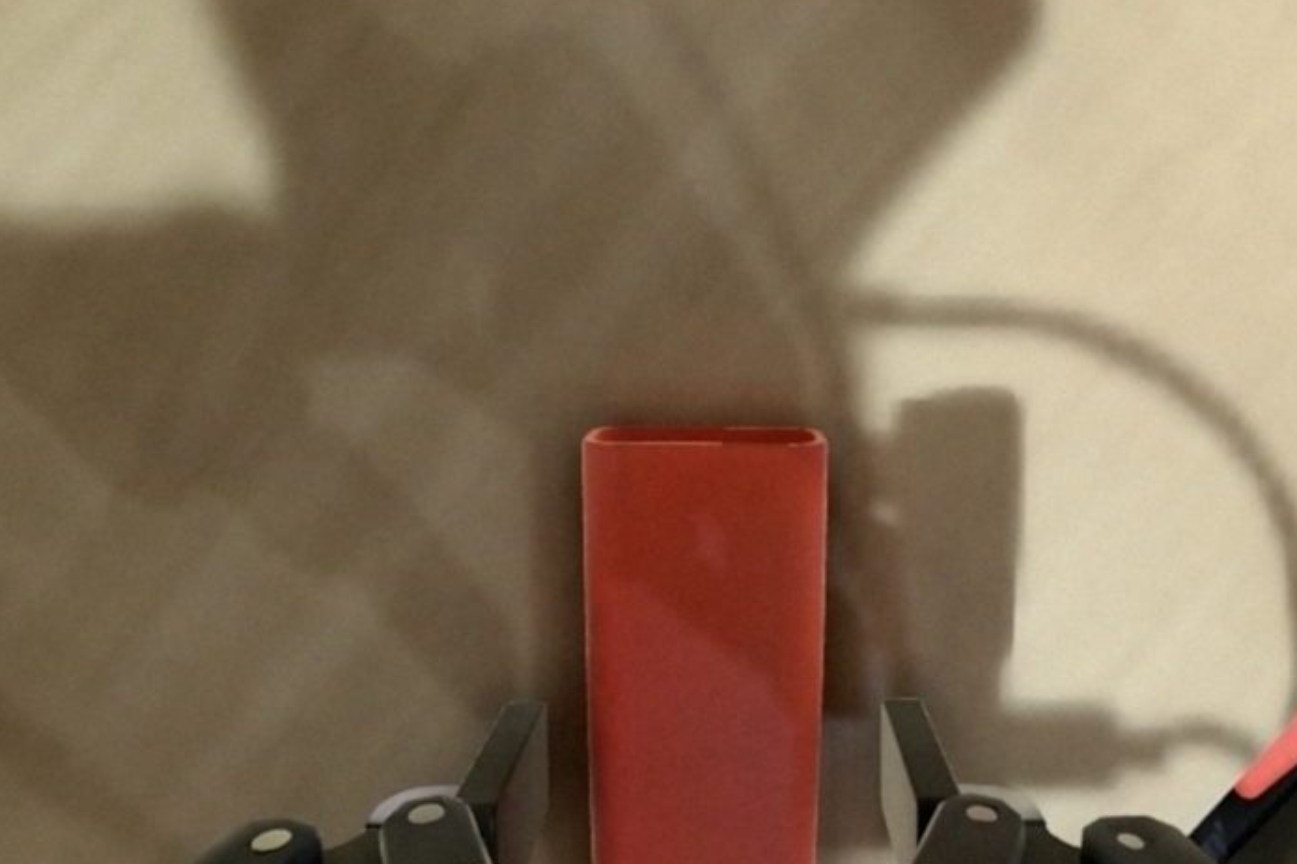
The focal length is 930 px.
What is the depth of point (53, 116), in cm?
17.4
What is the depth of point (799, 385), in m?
0.18
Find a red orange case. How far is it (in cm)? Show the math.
Pixel: (730, 713)
Edge pixels: (587, 692), (821, 692)
Size in the image = 821 - 587 = 234 px
True size ~ 4.1 cm
Distance from the camera = focal length * true size / size in the image = 930 * 4.1 / 234 = 16.3 cm
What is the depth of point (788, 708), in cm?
16.2
